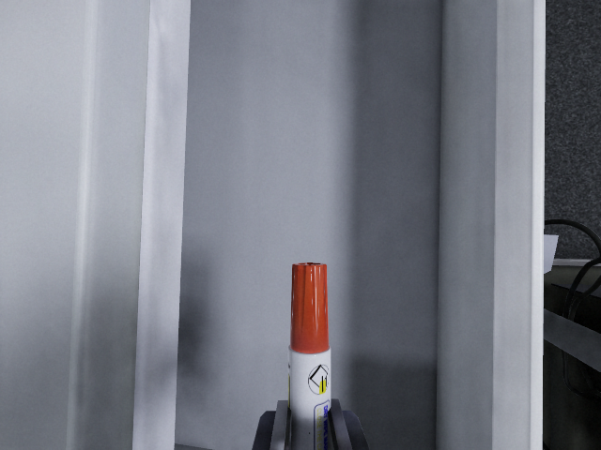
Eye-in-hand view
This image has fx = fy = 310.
- How far away does pixel [558, 128] sit from the point where this was shot (mm)?
- Its depth is about 900 millimetres.
- Which is the more faraway one, pixel [559, 142] or pixel [163, 383]?
- Pixel [559, 142] is the farther one.
- I want to know how far pixel [522, 52] is from the camera. (Unit: mm)
- It's 161 millimetres away.
- Pick the nearer of pixel [418, 94] and pixel [553, 389].
- Closer: pixel [418, 94]
